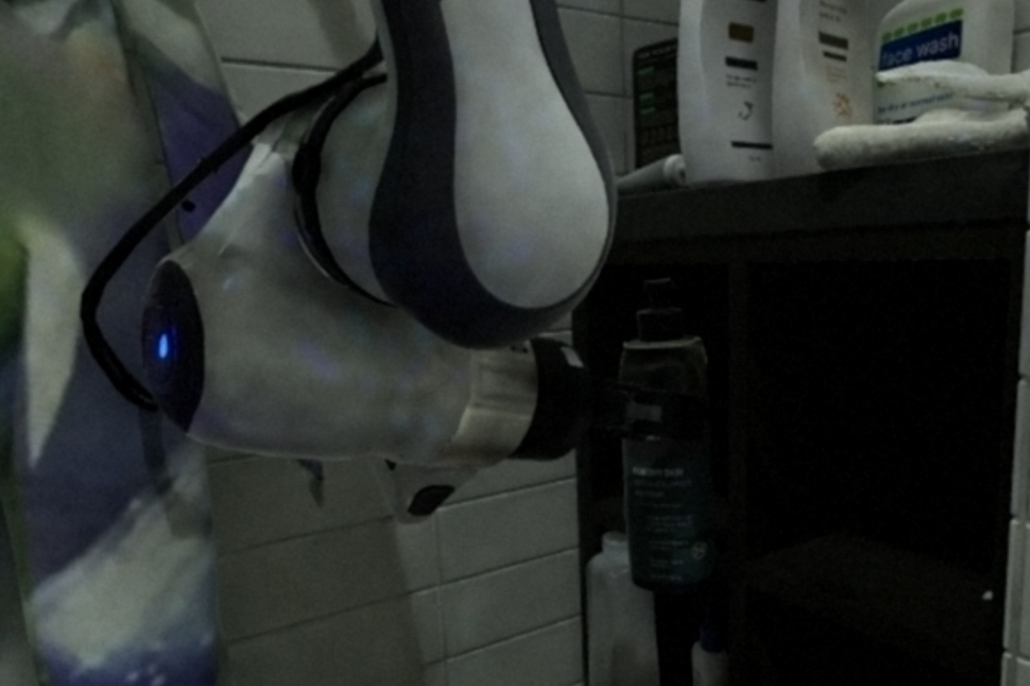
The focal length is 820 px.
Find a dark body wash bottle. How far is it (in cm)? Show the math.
Location: (653, 514)
Endpoints: (626, 517), (714, 512)
Apparent size = sqrt((714 - 626)^2 + (517 - 512)^2) = 88 px
Physical size: about 6.3 cm
Depth = focal length * physical size / apparent size = 820 * 6.3 / 88 = 58.7 cm
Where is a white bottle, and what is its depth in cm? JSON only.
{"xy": [806, 80], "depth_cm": 57.8}
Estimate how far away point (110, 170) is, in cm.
41.4
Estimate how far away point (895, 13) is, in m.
0.642
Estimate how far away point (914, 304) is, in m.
0.709
